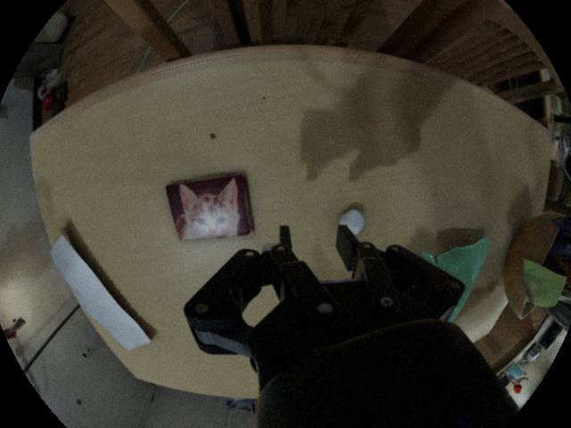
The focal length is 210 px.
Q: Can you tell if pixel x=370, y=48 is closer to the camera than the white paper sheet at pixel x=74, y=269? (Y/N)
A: N.
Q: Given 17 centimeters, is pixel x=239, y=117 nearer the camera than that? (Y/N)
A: N.
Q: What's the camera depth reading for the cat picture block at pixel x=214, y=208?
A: 23.4 centimeters.
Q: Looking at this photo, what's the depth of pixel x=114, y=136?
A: 20.2 centimeters.
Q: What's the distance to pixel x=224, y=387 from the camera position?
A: 39.8 centimeters.
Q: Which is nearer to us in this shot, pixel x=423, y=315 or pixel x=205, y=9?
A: Pixel x=423, y=315.
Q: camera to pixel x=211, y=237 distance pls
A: 24.8 centimeters.
